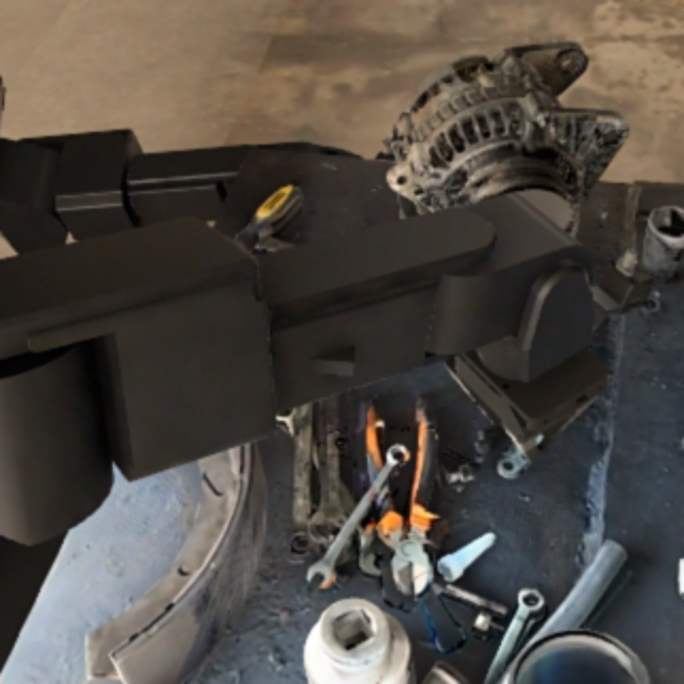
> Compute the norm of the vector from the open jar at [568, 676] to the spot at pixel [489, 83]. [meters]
0.420
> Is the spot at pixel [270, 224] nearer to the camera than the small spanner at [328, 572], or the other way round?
small spanner at [328, 572]
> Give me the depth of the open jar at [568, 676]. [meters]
0.670
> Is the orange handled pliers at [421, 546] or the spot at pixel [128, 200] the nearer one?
orange handled pliers at [421, 546]
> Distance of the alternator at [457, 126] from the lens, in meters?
0.821
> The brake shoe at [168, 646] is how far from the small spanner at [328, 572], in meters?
0.122
